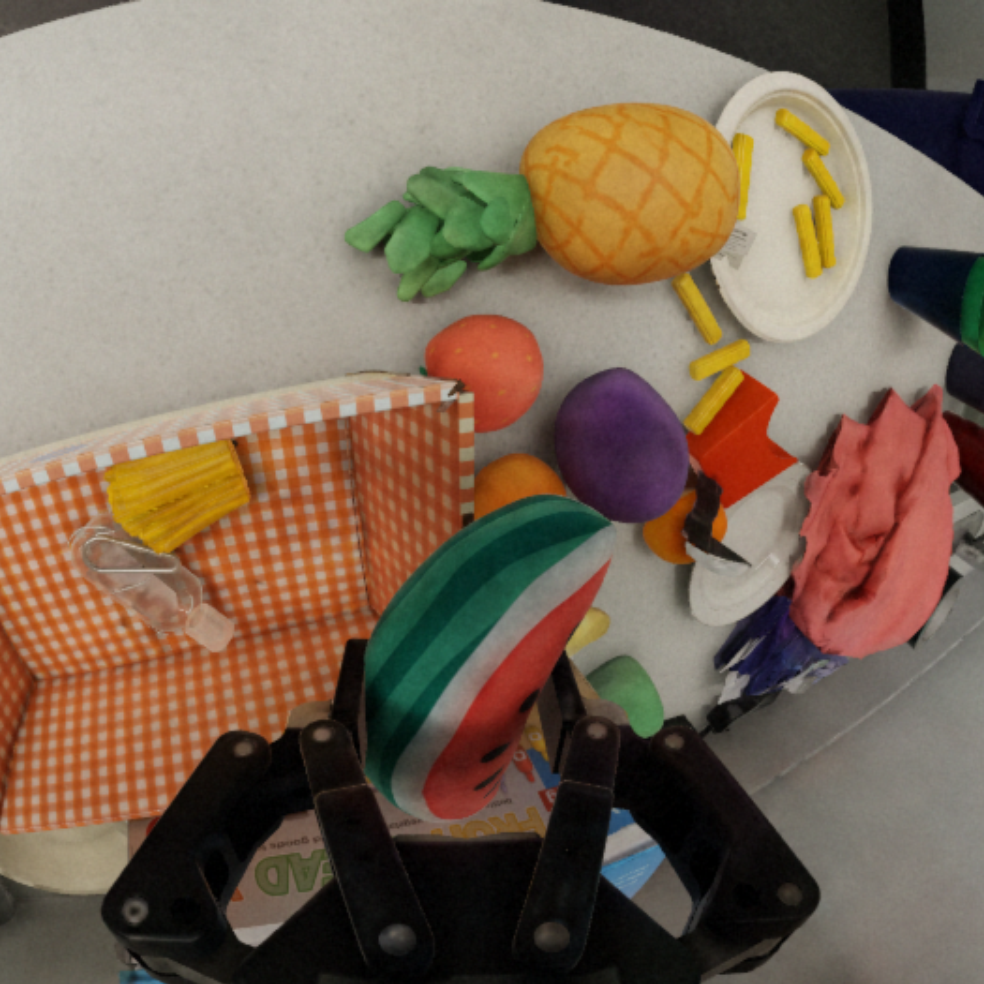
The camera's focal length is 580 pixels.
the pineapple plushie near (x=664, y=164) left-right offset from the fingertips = right 8.1 centimeters
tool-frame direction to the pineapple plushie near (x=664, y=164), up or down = up
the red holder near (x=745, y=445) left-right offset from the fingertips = right 19.5 centimeters
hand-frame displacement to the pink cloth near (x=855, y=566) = right 37.1 centimeters, down 9.1 centimeters, forward 21.8 centimeters
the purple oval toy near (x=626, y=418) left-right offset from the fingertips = right 8.5 centimeters
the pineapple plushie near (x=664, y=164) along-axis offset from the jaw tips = 7.3 centimeters
